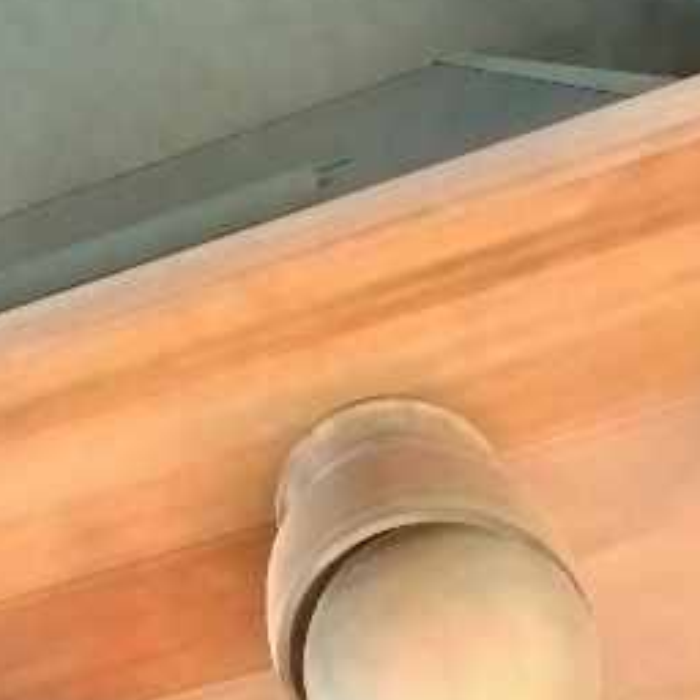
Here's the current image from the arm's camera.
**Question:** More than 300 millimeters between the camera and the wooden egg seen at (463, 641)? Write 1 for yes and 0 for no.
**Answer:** 0

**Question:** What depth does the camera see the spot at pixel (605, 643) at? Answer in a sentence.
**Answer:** The range from the camera to the spot at pixel (605, 643) is 238 millimeters.

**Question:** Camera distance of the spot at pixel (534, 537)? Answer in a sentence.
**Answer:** In camera coordinates, the spot at pixel (534, 537) has a depth of 169 millimeters.

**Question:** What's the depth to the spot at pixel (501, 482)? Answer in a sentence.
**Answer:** The spot at pixel (501, 482) appears at a camera distance of 182 millimeters.

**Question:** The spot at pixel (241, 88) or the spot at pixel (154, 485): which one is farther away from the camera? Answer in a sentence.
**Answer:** Between the spot at pixel (241, 88) and the spot at pixel (154, 485), the more distant from the lens is the spot at pixel (241, 88).

